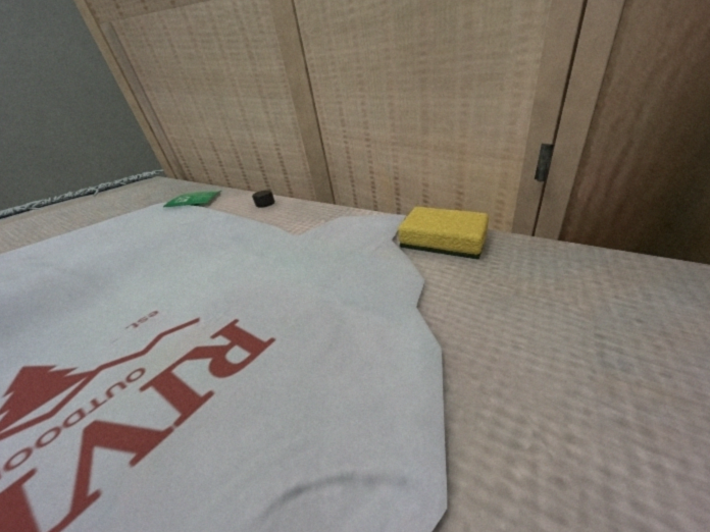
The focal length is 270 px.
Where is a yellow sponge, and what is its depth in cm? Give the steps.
Location: (468, 230)
Edge pixels: (401, 223), (485, 237)
Size in the image = sqrt((485 - 401)^2 + (237 - 223)^2) = 85 px
True size: about 9.8 cm
Depth = focal length * true size / size in the image = 270 * 9.8 / 85 = 31.1 cm
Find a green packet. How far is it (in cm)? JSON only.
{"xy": [194, 198], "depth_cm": 54.0}
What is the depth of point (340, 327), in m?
0.225
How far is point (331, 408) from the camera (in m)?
0.169
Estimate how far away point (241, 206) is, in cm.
51.3
